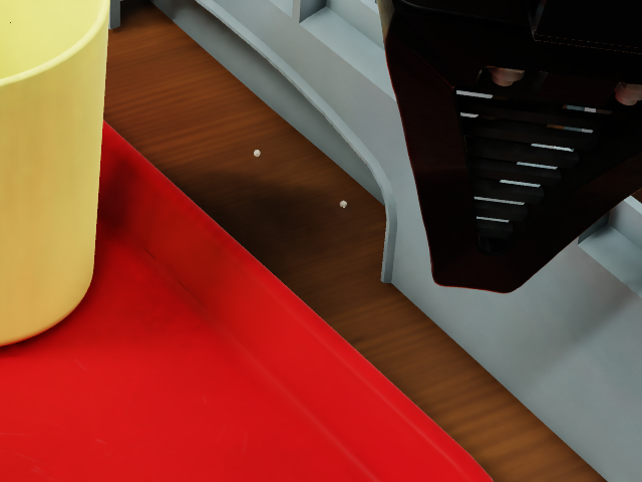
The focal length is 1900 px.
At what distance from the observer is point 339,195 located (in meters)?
0.538

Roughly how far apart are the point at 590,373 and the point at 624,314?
0.89 inches

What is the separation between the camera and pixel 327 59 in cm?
50.0

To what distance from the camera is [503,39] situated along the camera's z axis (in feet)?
0.943

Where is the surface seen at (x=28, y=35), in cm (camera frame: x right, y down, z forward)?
(-7.5, -5.2, 48.5)

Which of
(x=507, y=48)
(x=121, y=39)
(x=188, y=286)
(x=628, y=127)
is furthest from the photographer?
(x=121, y=39)

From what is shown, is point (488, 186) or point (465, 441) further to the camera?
point (465, 441)

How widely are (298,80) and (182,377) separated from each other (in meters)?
0.093

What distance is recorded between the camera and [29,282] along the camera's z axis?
0.462 metres

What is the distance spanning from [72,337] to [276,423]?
6.1 cm

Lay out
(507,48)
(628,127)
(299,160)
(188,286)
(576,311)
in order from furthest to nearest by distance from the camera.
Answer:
1. (299,160)
2. (188,286)
3. (576,311)
4. (628,127)
5. (507,48)

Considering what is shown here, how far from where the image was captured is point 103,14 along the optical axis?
44.2 cm

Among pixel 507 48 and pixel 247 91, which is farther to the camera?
pixel 247 91

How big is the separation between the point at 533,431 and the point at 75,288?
0.393 feet

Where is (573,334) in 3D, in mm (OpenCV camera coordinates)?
(59, 22, 442)

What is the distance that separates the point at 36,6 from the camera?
0.479 meters

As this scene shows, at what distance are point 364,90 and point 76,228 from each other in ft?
0.272

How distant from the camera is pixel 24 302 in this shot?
466 millimetres

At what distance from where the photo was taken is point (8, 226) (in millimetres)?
447

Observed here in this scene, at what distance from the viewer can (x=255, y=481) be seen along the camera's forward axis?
0.441 meters

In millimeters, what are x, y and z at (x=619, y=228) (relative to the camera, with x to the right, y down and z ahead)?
(68, -3, 430)

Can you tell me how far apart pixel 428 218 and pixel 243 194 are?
0.209m
